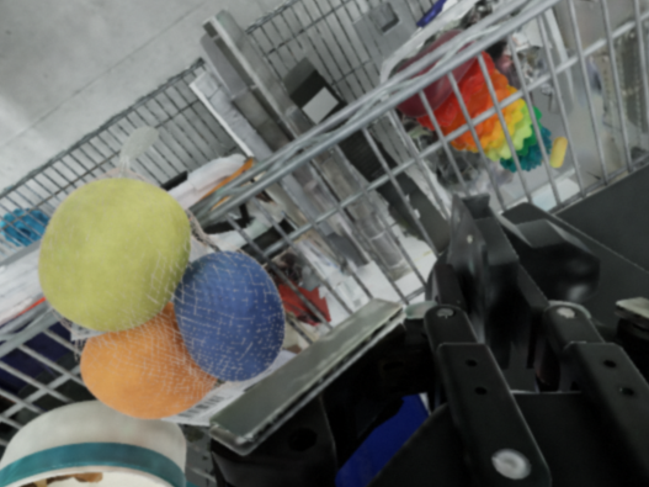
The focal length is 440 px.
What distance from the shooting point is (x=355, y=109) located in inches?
10.86

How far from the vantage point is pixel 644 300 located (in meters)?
0.112

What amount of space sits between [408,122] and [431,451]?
72.3cm

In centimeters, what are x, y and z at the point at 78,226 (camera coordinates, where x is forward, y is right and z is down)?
(21.4, -11.0, -0.8)

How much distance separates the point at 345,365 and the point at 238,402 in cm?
2.5

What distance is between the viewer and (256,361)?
0.880 feet

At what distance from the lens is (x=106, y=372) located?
25.8 centimetres

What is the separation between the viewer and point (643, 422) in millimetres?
72

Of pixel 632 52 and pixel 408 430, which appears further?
pixel 632 52

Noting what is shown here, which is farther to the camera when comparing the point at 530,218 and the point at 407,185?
the point at 407,185

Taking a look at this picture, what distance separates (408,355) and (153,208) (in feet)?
0.517

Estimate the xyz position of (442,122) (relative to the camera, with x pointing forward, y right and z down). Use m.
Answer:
(0.662, 0.184, -0.186)

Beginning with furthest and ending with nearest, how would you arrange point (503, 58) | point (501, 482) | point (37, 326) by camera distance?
point (503, 58)
point (37, 326)
point (501, 482)

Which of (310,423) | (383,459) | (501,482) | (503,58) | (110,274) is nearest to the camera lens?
(501,482)

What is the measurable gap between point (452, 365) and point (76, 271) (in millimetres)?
189

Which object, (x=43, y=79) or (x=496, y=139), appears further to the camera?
(x=43, y=79)

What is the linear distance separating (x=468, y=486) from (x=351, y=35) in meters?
0.972

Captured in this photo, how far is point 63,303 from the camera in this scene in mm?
230

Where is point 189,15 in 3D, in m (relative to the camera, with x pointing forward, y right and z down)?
(0.864, -0.249, -0.428)

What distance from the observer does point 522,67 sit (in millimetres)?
753

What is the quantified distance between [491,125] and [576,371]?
2.086 feet

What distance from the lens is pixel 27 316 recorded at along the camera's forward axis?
0.320 meters

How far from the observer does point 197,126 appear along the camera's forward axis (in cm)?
97.6
